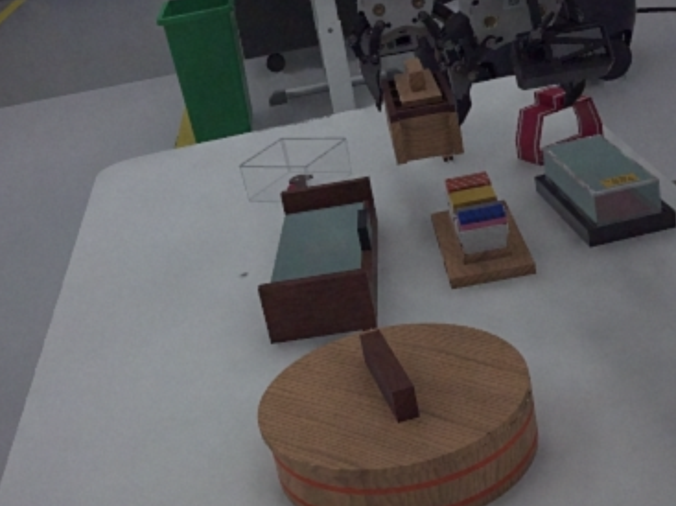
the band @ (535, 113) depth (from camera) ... 116.2 centimetres
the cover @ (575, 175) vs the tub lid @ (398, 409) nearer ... the tub lid
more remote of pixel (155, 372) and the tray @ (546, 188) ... the tray @ (546, 188)
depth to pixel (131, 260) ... 114.6 centimetres
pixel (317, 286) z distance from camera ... 88.9 centimetres
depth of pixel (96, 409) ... 86.7 centimetres
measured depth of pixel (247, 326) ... 95.1 centimetres
